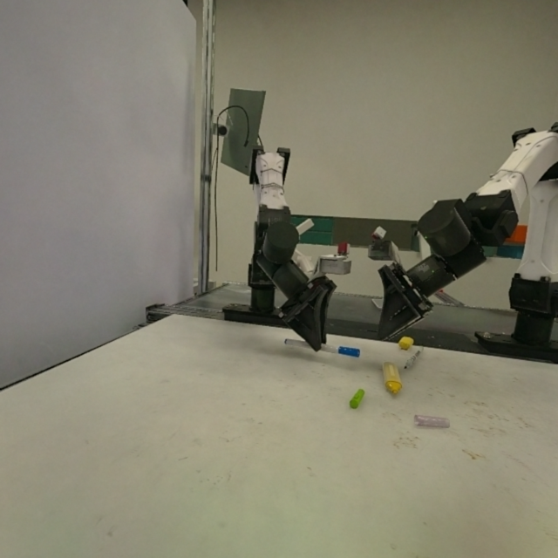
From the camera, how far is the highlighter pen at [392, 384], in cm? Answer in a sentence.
The camera is 46.9 centimetres from the highlighter pen at [392, 384].
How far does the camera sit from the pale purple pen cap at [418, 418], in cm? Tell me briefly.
Depth: 38.4 centimetres.
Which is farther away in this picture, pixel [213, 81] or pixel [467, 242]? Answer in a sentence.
I'd go with pixel [213, 81].
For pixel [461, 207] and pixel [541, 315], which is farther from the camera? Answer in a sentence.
The more distant is pixel [541, 315].
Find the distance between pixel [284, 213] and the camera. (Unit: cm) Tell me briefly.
Depth: 63.2 centimetres.
